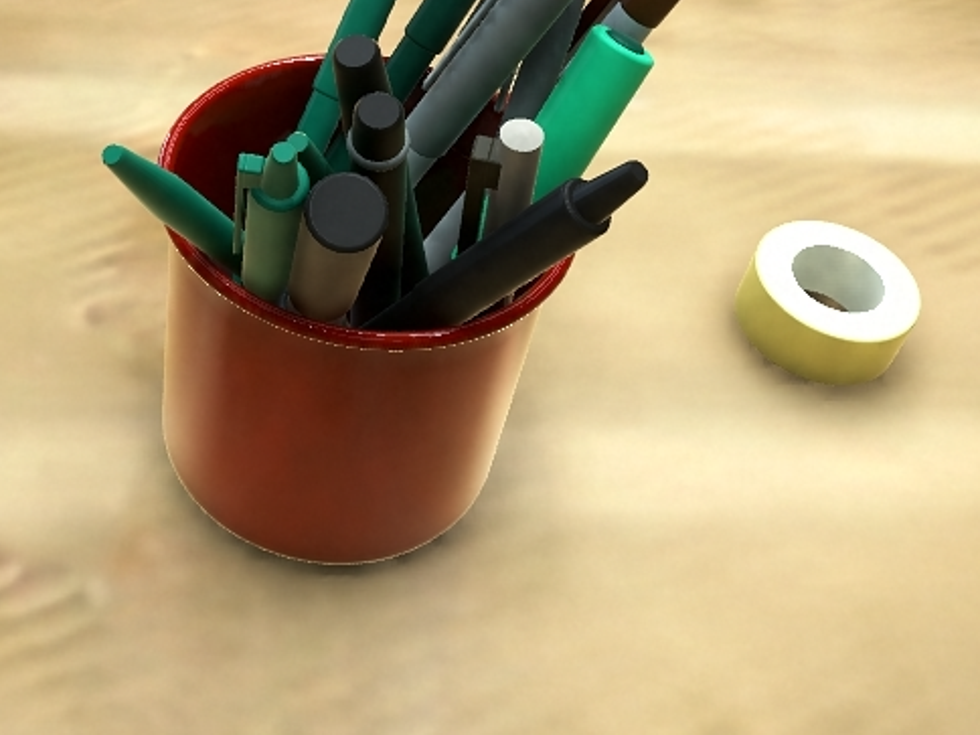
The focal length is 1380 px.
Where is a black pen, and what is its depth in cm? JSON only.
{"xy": [574, 201], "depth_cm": 22.4}
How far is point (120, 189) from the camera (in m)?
0.383
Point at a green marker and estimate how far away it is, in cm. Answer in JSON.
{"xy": [207, 227], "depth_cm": 24.0}
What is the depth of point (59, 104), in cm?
40.6
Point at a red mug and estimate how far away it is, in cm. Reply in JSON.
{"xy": [367, 432], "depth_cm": 27.0}
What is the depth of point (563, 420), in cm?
34.6
